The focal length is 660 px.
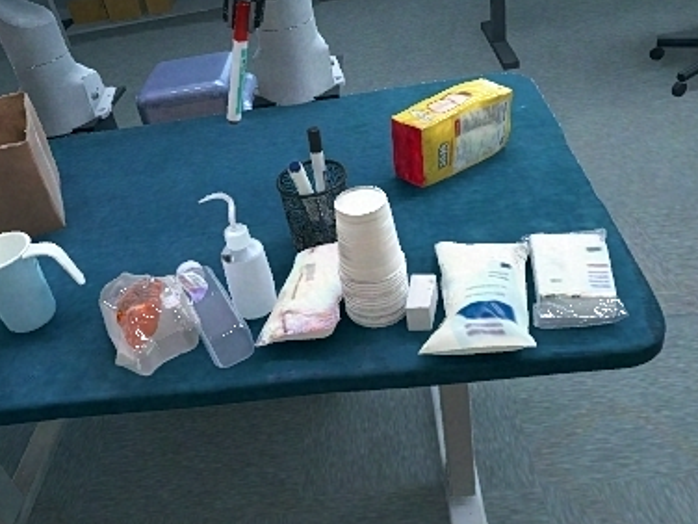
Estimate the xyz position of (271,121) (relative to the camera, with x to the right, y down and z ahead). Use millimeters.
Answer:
(-141, -258, 1196)

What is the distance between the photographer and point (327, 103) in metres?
1.223

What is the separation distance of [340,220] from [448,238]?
0.220 m

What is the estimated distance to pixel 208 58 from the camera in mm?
1439

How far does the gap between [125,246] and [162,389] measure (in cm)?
30.7

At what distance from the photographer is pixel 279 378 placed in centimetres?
69.5

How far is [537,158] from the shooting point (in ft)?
3.146

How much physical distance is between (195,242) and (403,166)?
31.4cm

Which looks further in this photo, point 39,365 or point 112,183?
point 112,183

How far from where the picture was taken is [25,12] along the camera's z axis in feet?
3.876

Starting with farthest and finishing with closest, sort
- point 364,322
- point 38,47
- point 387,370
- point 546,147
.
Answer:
point 38,47 → point 546,147 → point 364,322 → point 387,370

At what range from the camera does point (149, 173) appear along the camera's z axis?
1.105 meters

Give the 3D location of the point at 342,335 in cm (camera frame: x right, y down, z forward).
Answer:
(-0.7, 8.0, 73.1)

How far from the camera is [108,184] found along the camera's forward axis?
1.096 metres

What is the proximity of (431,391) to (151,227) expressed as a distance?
34.00 inches

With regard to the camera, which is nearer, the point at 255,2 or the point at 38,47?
the point at 255,2

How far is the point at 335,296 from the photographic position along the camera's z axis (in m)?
0.736
